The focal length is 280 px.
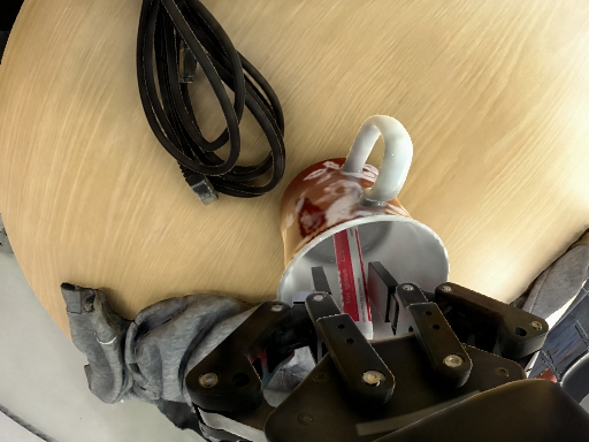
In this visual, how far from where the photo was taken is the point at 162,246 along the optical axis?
0.223 meters

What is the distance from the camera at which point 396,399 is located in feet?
0.200

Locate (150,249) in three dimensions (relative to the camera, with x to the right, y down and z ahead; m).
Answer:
(-0.129, 0.025, 0.224)

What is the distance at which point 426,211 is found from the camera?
0.215 meters

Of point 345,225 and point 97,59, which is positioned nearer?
point 345,225

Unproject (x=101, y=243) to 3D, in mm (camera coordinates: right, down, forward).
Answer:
(-184, 21, 219)

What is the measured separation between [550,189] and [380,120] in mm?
259

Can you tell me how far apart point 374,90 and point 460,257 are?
0.605ft

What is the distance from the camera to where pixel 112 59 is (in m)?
0.145

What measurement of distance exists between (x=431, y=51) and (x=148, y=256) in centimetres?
28.6

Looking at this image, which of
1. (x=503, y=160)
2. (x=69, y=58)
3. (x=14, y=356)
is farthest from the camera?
(x=14, y=356)

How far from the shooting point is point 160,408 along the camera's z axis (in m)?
0.256

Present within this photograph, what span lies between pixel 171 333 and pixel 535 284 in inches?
16.65

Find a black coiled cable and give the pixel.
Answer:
(192, 23)

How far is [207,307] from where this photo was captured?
22.7 centimetres

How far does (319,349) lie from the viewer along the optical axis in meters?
0.098

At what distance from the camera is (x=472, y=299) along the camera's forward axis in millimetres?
100

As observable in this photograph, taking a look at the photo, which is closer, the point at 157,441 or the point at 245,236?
the point at 245,236
